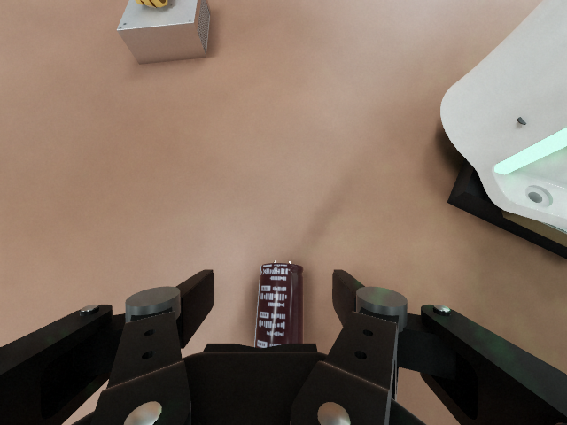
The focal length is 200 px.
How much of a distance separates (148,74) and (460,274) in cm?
42.3

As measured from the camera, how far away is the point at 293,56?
278 mm

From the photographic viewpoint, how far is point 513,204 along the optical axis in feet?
0.455

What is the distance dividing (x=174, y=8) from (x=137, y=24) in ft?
0.171

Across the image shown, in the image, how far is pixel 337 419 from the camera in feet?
0.088

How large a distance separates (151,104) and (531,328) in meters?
0.425

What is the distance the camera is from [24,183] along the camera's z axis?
8.32 inches

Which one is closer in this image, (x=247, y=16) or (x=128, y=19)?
(x=128, y=19)

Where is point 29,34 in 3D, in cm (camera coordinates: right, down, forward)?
(-42.0, -29.6, 32.9)

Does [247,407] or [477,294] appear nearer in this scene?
[247,407]

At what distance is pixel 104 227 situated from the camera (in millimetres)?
188

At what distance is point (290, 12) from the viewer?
322 millimetres

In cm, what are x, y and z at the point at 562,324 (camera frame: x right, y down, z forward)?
(20.2, 8.1, 14.4)

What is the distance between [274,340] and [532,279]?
0.676 ft

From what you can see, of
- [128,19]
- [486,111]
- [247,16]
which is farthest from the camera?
[247,16]

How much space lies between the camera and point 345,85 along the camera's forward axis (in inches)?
9.86

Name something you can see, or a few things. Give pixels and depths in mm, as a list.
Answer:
- silver metal box [182, 31]: 254 mm
- maroon electrolytic capacitor [278, 301]: 127 mm

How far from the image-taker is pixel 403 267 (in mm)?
163
